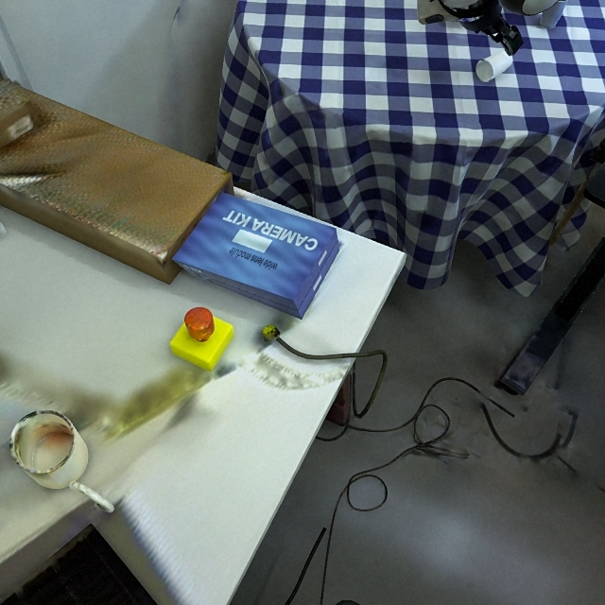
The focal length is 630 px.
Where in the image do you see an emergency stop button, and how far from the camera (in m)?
(198, 340), 0.906 m

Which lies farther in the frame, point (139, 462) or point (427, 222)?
point (427, 222)

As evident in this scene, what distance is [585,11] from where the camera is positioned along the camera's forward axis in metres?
1.391

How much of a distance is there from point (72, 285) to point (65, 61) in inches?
21.75

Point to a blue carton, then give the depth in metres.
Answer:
(246, 243), 0.962 metres

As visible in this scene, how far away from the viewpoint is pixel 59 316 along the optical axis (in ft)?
3.155

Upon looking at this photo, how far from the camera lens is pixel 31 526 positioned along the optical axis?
800mm

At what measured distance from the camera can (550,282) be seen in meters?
1.913

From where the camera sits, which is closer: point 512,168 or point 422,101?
point 422,101

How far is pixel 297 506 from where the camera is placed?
1.553 m

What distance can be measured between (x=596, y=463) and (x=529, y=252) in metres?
0.600

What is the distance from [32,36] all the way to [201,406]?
78.8 cm

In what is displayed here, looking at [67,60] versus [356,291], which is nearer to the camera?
[356,291]

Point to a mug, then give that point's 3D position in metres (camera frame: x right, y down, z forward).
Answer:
[43, 437], at (-0.348, 0.181, 0.846)

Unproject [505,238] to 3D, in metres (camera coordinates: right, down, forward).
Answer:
(0.480, -0.151, 1.492)

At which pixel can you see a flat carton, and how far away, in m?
[122,204], 0.983 m

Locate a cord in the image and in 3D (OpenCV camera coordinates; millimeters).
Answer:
(300, 354), at (-3, 75, 920)

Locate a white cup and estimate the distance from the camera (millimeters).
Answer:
(500, 64), 1240 millimeters

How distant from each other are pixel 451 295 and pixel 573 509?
0.661 m

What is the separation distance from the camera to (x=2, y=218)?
1058 millimetres

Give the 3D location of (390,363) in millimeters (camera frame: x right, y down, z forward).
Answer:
(247, 170, 1761)

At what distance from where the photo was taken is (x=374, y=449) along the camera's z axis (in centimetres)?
163.1

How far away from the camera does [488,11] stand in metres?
0.993
